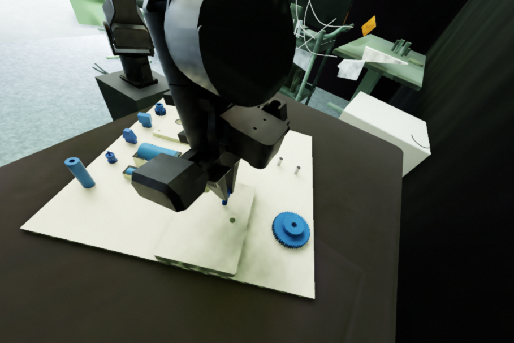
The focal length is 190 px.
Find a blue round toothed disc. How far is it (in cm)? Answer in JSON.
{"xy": [289, 234], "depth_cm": 29.6}
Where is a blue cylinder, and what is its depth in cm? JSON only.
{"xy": [77, 168], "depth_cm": 26.0}
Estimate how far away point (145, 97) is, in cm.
47.4
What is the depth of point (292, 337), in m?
0.234
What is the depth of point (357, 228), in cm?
35.8
